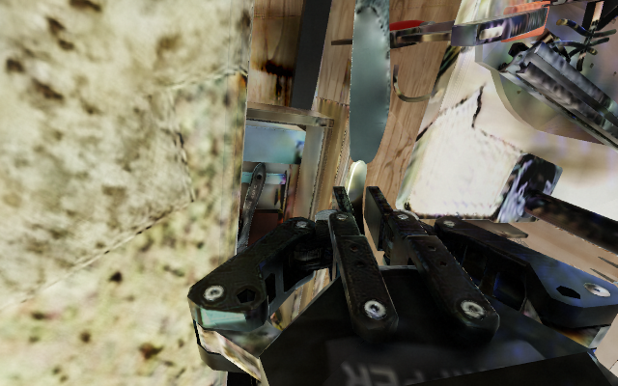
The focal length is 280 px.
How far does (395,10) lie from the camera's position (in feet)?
3.323

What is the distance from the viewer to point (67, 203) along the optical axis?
119mm

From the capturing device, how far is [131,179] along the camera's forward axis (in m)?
0.123

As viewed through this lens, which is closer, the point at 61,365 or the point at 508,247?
the point at 508,247

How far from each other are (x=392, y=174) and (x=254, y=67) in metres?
0.767

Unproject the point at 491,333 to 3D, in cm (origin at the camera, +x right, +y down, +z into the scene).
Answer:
(4.4, 3.4, 6.7)

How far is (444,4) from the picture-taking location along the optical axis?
106.1cm

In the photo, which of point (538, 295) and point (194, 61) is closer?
point (538, 295)

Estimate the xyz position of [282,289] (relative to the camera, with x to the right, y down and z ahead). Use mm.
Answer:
(-10, 38, 109)

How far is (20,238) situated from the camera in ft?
0.390

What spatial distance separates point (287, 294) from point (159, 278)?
3.07 inches

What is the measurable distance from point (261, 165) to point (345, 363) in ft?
1.328

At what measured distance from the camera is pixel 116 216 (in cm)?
12.7

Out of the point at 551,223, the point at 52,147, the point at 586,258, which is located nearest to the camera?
the point at 52,147

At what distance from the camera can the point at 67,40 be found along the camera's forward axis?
0.322 feet

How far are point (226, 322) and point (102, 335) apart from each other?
0.397 feet

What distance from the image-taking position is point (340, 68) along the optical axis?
103.4 centimetres

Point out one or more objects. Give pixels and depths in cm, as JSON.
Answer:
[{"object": "dinner knife", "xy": [366, 41], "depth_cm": 13.3}]
